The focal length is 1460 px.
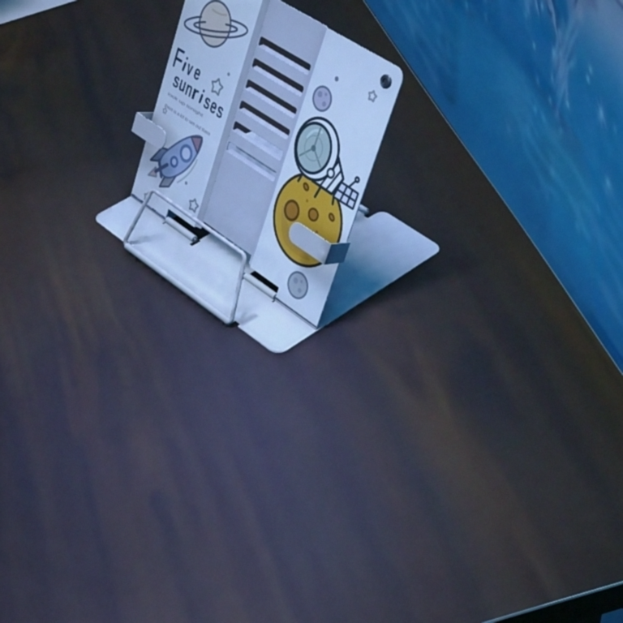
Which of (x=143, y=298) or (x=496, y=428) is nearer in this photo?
(x=496, y=428)

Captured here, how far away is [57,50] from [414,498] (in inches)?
23.01

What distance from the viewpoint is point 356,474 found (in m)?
0.905

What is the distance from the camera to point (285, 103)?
3.950 feet

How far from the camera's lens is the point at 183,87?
106.1 cm

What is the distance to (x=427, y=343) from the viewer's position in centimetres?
99.0

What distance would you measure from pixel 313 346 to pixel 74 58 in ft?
1.372

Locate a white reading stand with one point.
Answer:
(186, 165)

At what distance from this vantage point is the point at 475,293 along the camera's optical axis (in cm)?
102.7

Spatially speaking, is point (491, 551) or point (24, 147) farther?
point (24, 147)

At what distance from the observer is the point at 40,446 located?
927 mm

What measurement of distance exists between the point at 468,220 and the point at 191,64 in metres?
0.233

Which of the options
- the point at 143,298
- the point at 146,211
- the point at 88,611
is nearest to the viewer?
the point at 88,611

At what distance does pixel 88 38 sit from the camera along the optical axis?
4.211 ft

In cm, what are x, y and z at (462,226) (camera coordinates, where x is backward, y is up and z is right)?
(-108.1, 6.3, 11.2)

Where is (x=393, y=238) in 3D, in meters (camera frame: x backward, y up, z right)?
(-1.069, 0.053, 0.060)

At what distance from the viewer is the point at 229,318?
1.001 meters

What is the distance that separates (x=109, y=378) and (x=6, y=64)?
404 mm
